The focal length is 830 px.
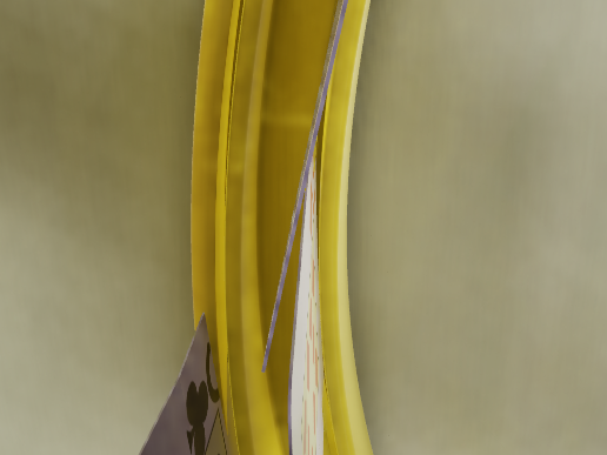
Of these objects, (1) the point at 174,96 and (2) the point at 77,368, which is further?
(2) the point at 77,368

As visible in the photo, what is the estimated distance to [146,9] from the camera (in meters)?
0.152

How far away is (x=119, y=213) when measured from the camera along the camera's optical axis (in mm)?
170

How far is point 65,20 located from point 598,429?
0.474 feet

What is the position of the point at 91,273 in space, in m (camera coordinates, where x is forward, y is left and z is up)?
(0.176, 0.045, -0.010)

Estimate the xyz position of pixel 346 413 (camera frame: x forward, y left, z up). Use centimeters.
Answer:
(16.8, -0.9, -3.7)

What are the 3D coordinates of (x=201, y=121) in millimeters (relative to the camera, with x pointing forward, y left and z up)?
(114, 14, 15)

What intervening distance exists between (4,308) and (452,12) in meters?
0.112

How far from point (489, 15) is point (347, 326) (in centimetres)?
6.8

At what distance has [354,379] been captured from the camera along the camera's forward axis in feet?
0.592

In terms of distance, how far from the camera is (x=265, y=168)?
144mm

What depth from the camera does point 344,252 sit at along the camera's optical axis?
0.542 feet

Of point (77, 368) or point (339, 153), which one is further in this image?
point (77, 368)

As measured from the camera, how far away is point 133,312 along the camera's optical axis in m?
0.180

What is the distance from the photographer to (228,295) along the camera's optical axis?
0.126 metres

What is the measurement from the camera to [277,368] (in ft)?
0.530

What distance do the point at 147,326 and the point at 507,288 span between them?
7.8 centimetres

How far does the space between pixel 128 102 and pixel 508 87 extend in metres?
0.072

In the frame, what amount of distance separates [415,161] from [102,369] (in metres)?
0.084

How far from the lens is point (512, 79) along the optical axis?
6.11 inches
